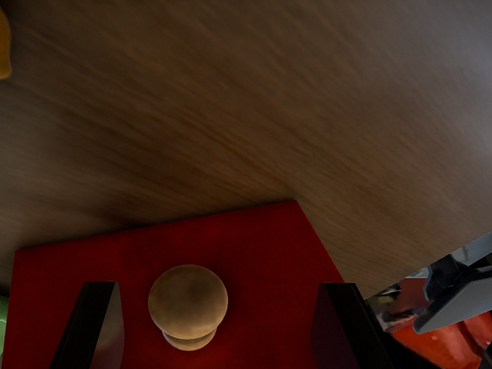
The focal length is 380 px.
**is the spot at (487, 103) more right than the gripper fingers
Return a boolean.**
true

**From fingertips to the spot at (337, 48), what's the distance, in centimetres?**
7.9 cm

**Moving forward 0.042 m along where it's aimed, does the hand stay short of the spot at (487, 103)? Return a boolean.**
true

